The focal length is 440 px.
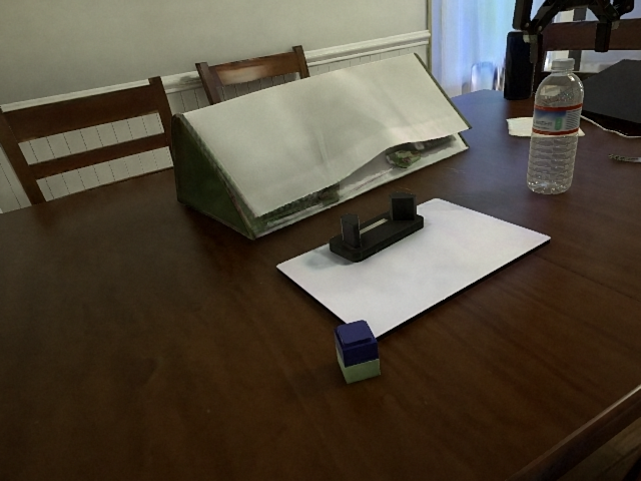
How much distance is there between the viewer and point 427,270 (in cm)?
53.4

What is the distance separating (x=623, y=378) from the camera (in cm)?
36.7

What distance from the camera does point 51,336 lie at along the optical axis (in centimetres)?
52.3

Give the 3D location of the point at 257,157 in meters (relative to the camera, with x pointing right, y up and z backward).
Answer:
(-0.099, 0.131, -0.703)

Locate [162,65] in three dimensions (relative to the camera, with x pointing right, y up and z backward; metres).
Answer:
(-0.545, 0.604, -1.530)

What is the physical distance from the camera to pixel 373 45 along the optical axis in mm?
1850

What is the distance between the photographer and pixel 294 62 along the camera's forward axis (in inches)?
66.36

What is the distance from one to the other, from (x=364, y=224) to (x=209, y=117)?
31.1 cm

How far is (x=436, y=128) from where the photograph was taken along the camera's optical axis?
859 mm

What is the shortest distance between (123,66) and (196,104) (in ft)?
0.87

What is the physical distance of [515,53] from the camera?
121.5 centimetres

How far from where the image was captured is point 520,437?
0.33 m

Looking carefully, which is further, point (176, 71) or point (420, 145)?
point (176, 71)

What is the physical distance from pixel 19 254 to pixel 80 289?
224mm

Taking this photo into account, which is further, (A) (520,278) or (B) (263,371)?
(A) (520,278)

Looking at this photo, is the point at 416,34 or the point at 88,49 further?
the point at 416,34

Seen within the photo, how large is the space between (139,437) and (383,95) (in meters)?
0.70
